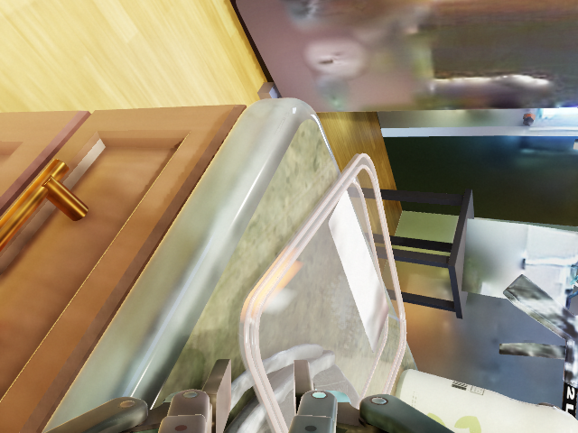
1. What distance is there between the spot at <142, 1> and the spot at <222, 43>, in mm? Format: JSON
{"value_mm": 357}
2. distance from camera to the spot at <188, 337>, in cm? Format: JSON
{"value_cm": 17}
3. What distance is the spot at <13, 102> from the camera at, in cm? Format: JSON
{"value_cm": 97}
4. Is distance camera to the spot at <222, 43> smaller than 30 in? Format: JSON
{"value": false}
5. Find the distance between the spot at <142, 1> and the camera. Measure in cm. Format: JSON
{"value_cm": 123}
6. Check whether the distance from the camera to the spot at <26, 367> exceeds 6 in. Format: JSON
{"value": true}
